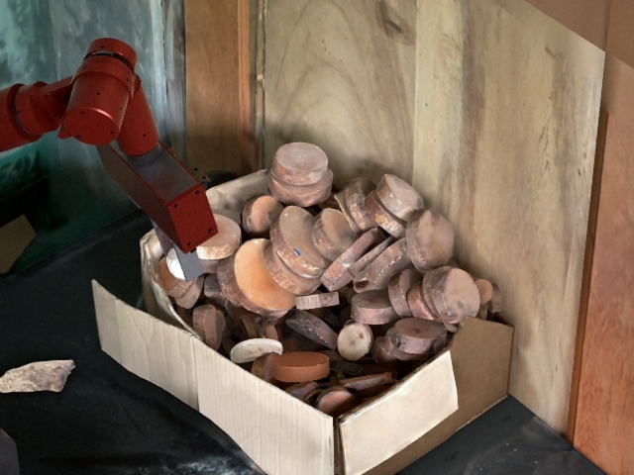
> the camera and pixel [292, 465] less than 10 feet apart? Reply YES or NO.
YES
> From the camera, how far is the loose disc near [423, 249]? (in feet) Leave out the unit.
7.9
> In the actual world, the small reddish brown disc near [310, 363] is how far from pixel [292, 465]? (in feet) Leave out the unit.
0.4
> distance from camera to the small reddish brown disc near [310, 363]? (in feet) Leave out the unit.
7.8
> distance camera pixel [393, 427]
(in feet) Leave out the unit.
7.7
